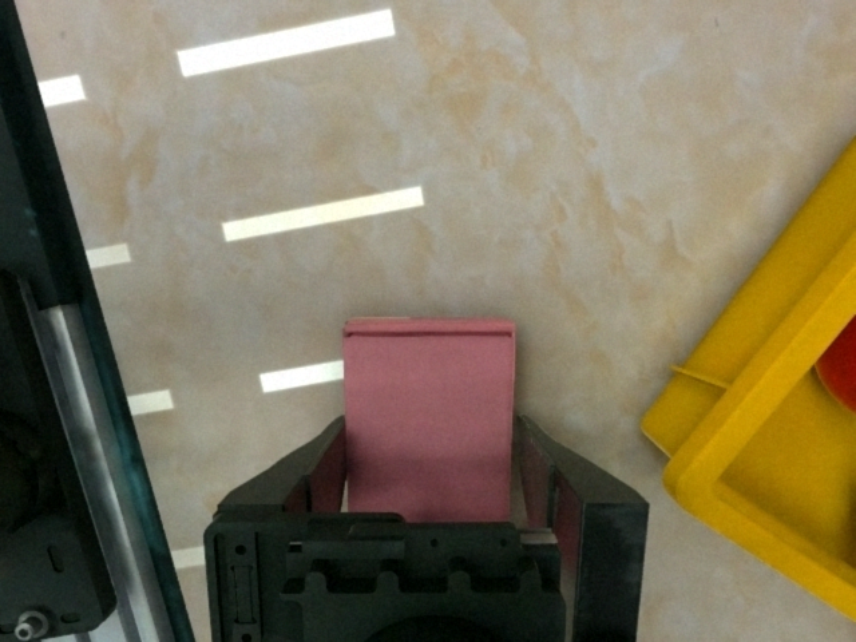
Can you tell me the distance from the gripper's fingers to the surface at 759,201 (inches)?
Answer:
8.2 in
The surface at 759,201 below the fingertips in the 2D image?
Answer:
no
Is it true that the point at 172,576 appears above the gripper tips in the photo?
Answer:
no
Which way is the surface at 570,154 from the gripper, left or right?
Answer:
right
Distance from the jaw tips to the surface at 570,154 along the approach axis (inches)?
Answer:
0.4 in
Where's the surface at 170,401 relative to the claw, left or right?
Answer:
left
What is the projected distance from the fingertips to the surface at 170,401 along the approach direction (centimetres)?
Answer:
1.2 cm
